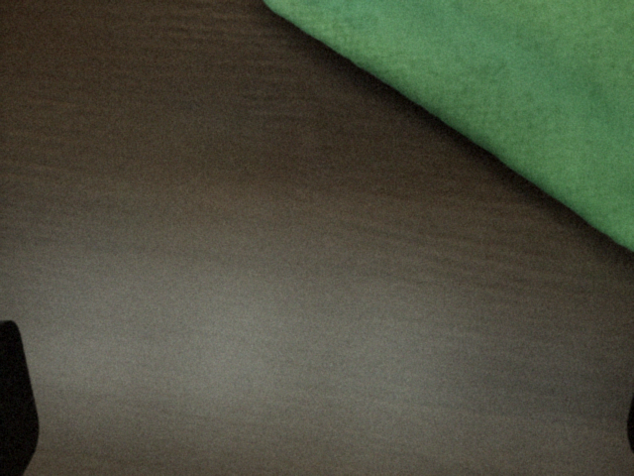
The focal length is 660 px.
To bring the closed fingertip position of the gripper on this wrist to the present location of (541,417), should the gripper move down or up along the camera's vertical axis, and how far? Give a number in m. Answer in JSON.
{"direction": "down", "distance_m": 0.038}

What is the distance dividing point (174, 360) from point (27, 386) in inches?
4.17

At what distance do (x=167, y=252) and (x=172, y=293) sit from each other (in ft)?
0.040

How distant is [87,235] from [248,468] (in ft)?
0.279

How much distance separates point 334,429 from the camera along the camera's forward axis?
0.648 feet

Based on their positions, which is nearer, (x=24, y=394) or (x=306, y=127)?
(x=24, y=394)

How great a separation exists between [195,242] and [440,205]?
0.071m

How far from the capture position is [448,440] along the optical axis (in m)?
0.196

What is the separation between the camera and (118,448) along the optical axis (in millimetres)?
202

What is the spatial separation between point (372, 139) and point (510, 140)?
0.037 meters

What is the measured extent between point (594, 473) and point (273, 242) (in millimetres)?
117

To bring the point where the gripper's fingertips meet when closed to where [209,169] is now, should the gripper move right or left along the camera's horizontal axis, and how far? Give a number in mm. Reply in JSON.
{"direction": "left", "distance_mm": 33}

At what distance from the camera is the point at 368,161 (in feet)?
0.608

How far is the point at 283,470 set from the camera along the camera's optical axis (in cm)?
20.0

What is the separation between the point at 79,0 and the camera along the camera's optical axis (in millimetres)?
182

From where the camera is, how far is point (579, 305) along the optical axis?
0.618 ft

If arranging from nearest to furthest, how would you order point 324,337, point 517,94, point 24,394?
point 24,394 < point 517,94 < point 324,337

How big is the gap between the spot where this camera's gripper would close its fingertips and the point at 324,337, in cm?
9.0

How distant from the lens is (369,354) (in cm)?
19.3

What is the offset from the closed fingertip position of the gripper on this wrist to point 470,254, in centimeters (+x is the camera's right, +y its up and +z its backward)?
(4.1, 1.0, -8.3)

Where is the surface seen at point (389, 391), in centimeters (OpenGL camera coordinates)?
(2.2, -4.5, -19.5)

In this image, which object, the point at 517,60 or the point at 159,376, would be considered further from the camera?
the point at 159,376

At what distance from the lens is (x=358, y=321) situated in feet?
0.630

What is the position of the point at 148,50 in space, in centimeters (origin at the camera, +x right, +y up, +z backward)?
(-4.7, 5.2, -18.4)

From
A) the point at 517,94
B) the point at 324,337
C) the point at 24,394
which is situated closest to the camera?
the point at 24,394

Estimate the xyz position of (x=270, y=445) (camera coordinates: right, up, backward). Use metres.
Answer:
(-0.014, -0.063, -0.199)

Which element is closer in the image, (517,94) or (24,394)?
(24,394)
